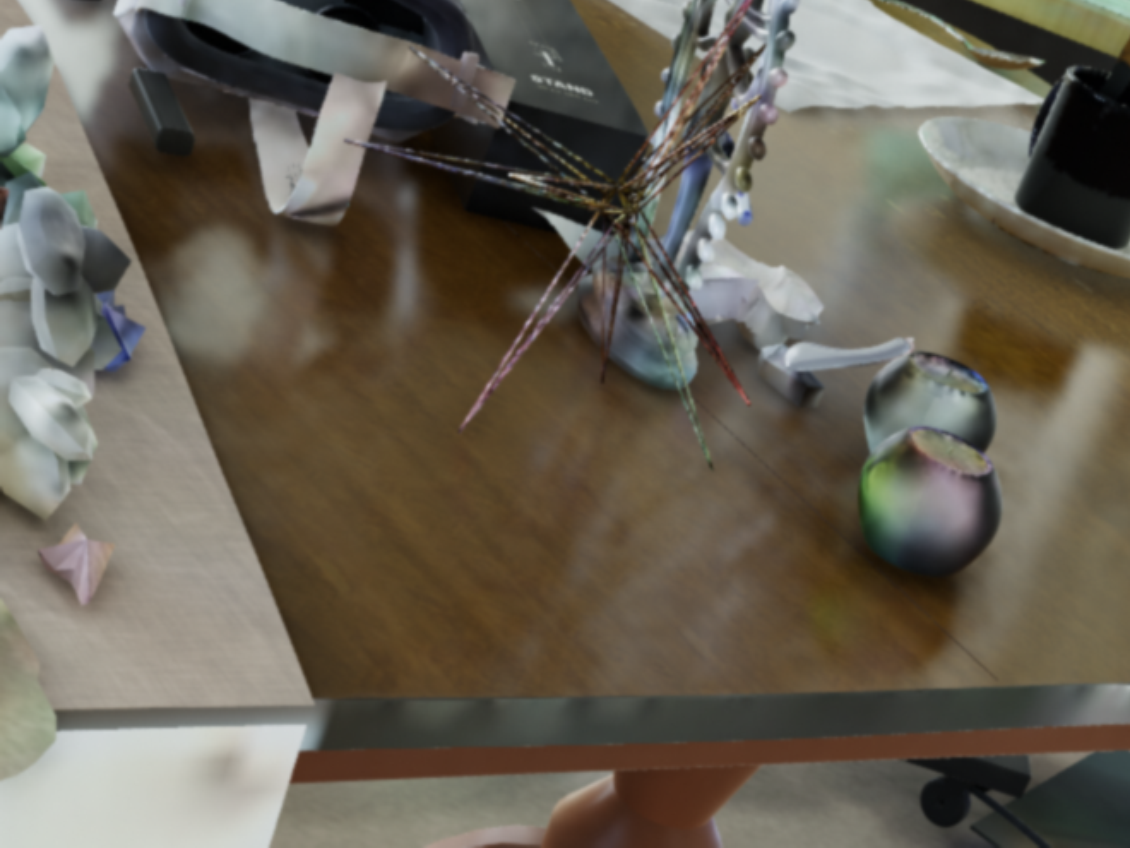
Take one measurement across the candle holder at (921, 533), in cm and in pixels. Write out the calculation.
True size ~ 6.5 cm
Edges: (862, 469), (994, 535)
Size in pixels = sqrt((994 - 862)**2 + (535 - 469)**2) = 148 px
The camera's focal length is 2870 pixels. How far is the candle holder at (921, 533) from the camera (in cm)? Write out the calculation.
Distance from the camera = focal length * true size / size in pixels = 2870 * 6.5 / 148 = 126.0 cm
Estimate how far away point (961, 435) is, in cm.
135.7
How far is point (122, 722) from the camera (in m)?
0.955
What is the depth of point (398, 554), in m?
1.124
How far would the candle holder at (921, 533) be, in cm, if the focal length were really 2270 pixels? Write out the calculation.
Distance from the camera = focal length * true size / size in pixels = 2270 * 6.5 / 148 = 99.7 cm
